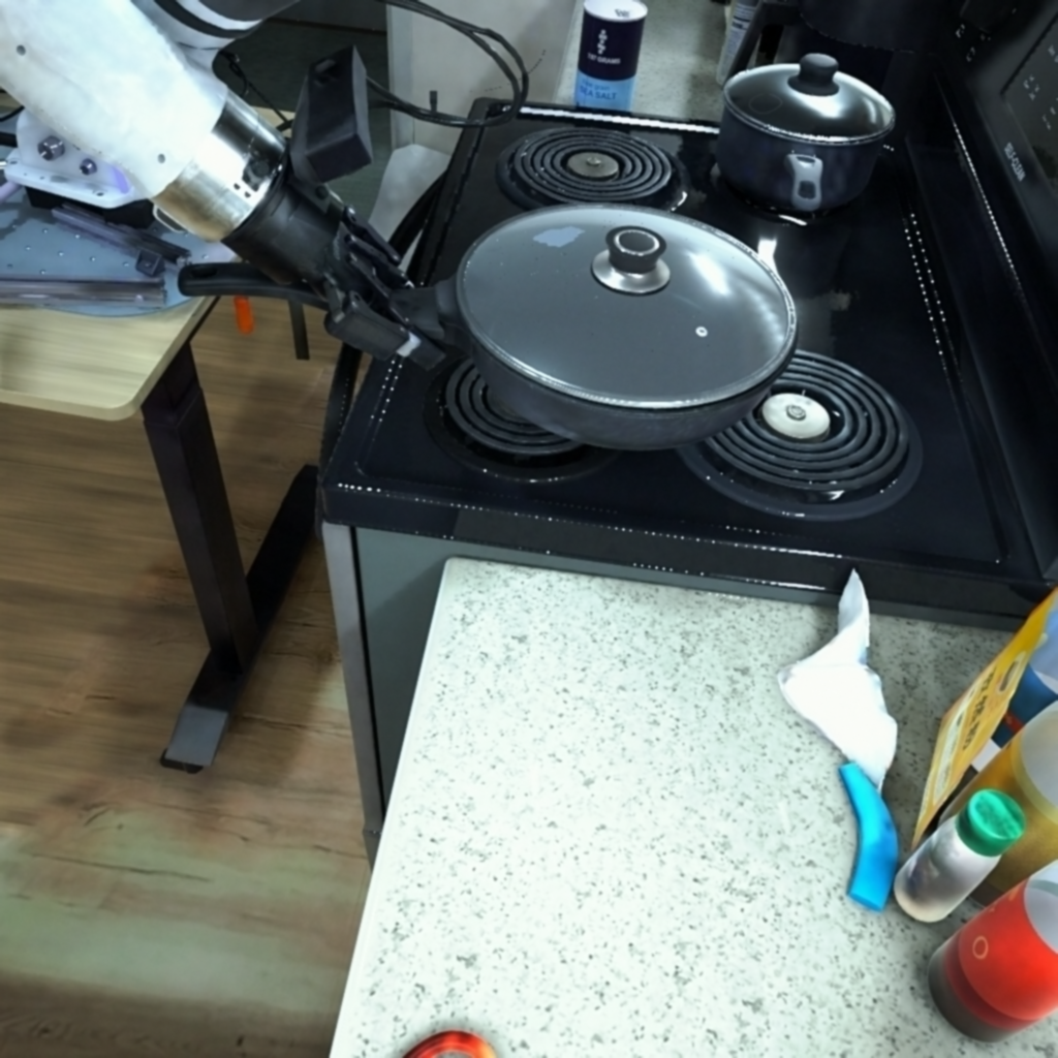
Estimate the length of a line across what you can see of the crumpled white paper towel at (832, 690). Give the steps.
Physical size: about 7.1 cm
Edge pixels: (788, 701), (880, 679)
Apparent size = sqrt((880 - 788)^2 + (701 - 679)^2) = 95 px
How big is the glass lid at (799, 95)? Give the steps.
Physical size: about 19.0 cm
Edge pixels: (726, 83), (894, 111)
Apparent size = sqrt((894 - 726)^2 + (111 - 83)^2) = 170 px
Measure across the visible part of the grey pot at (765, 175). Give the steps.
Physical size: about 17.8 cm
Edge pixels: (717, 141), (871, 172)
Apparent size = sqrt((871 - 717)^2 + (172 - 141)^2) = 157 px
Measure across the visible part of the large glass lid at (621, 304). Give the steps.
Physical size: about 26.4 cm
Edge pixels: (456, 277), (795, 333)
Apparent size = sqrt((795 - 456)^2 + (333 - 277)^2) = 344 px
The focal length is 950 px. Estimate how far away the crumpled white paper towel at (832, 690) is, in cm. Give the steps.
Distance from the camera = focal length * physical size / apparent size = 950 * 7.1 / 95 = 71.0 cm
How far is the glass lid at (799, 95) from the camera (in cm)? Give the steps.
Distance from the camera = focal length * physical size / apparent size = 950 * 19.0 / 170 = 106.2 cm
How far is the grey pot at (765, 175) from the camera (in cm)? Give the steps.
Distance from the camera = focal length * physical size / apparent size = 950 * 17.8 / 157 = 107.7 cm
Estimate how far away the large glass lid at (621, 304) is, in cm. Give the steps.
Distance from the camera = focal length * physical size / apparent size = 950 * 26.4 / 344 = 72.9 cm
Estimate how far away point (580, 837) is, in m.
0.627
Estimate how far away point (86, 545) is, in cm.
187.9
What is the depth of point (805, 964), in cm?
58.2
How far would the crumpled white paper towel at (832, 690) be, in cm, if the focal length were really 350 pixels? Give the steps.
Distance from the camera = focal length * physical size / apparent size = 350 * 7.1 / 95 = 26.2 cm
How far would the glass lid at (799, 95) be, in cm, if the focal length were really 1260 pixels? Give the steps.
Distance from the camera = focal length * physical size / apparent size = 1260 * 19.0 / 170 = 140.8 cm
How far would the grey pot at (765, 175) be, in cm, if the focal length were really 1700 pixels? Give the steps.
Distance from the camera = focal length * physical size / apparent size = 1700 * 17.8 / 157 = 192.7 cm
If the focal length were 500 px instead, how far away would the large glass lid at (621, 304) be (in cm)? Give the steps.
Distance from the camera = focal length * physical size / apparent size = 500 * 26.4 / 344 = 38.4 cm
